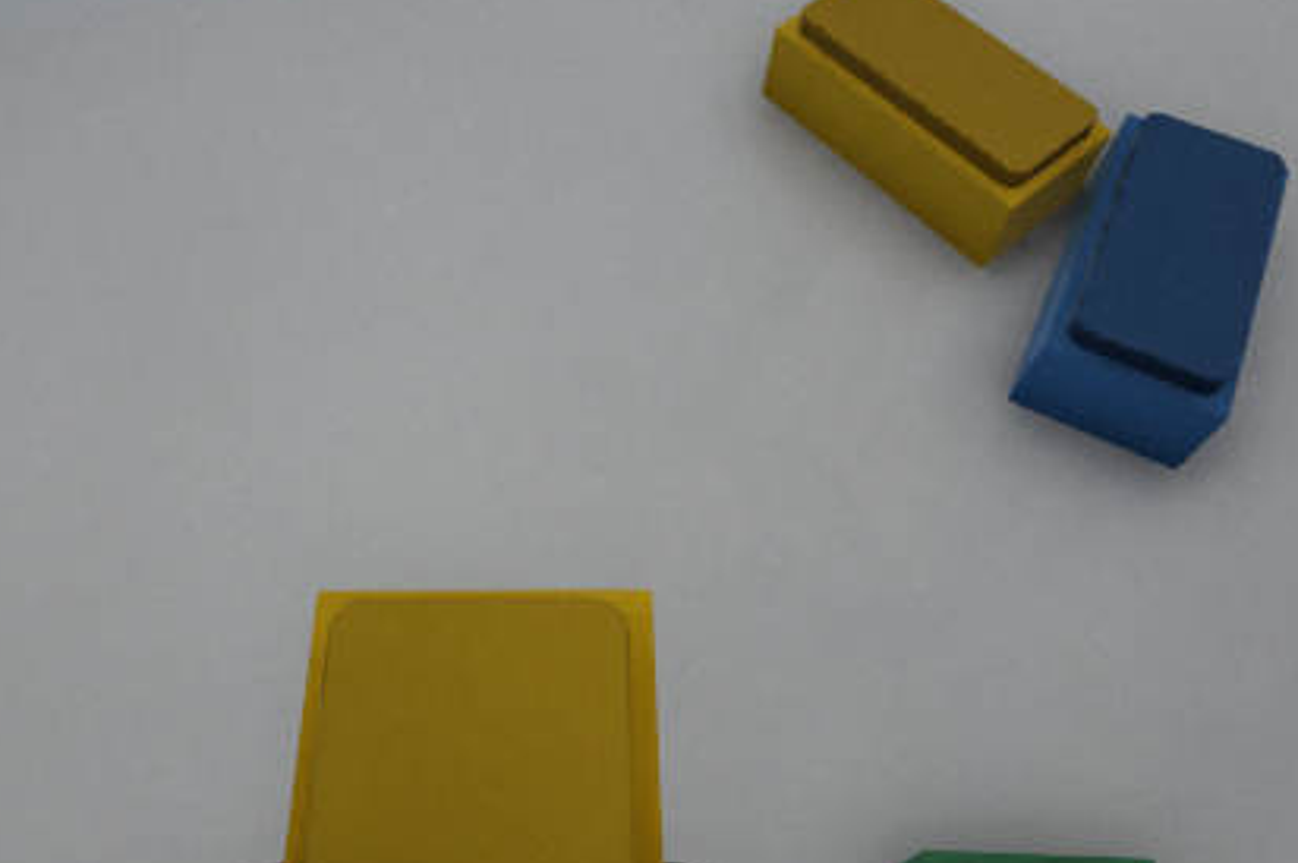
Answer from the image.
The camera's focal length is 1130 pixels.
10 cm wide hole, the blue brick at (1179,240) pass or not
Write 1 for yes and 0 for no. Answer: 1
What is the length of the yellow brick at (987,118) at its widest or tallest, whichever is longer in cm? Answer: 6.7
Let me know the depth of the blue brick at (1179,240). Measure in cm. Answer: 20.3
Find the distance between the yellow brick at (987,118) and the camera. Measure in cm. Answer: 21.8
